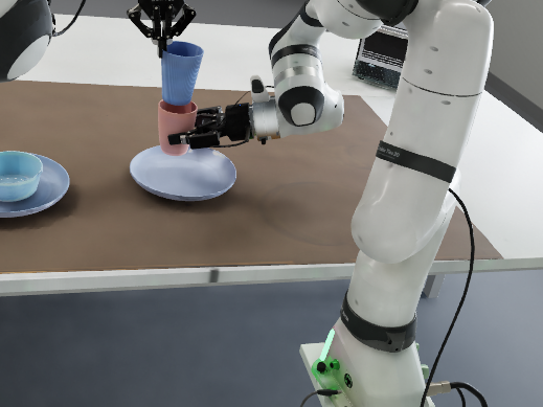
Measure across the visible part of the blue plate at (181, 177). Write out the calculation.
Physical size ≈ 22.1 cm
Opposite edges: (130, 173), (236, 173)
Size in the image = 236 - 130 = 106 px
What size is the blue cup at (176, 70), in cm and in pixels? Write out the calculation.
Physical size ≈ 12.7 cm
Opposite edges: (168, 103), (185, 41)
Size in the image = sqrt((185 - 168)^2 + (103 - 41)^2) = 64 px
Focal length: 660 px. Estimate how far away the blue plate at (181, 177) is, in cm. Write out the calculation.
Depth = focal length * physical size / size in the image = 660 * 22.1 / 106 = 137.6 cm
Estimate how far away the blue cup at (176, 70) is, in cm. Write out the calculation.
Depth = focal length * physical size / size in the image = 660 * 12.7 / 64 = 131.0 cm
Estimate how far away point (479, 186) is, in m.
1.544
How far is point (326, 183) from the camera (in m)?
1.454
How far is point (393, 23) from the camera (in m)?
0.857
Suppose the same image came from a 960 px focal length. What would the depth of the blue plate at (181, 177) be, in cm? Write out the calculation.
Depth = focal length * physical size / size in the image = 960 * 22.1 / 106 = 200.2 cm
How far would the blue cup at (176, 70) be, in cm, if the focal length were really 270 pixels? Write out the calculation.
Depth = focal length * physical size / size in the image = 270 * 12.7 / 64 = 53.6 cm
